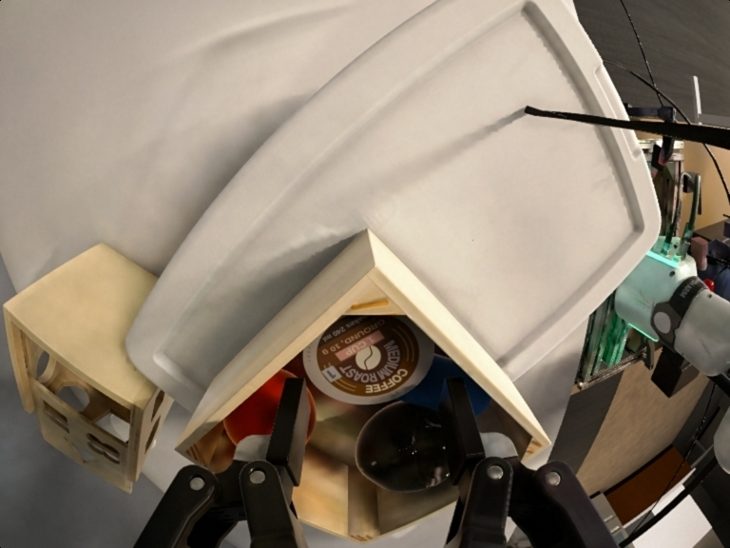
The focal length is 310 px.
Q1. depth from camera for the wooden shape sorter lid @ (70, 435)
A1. roughly 181 mm

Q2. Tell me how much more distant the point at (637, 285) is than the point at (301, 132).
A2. roughly 256 mm

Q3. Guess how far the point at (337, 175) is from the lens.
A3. roughly 134 mm

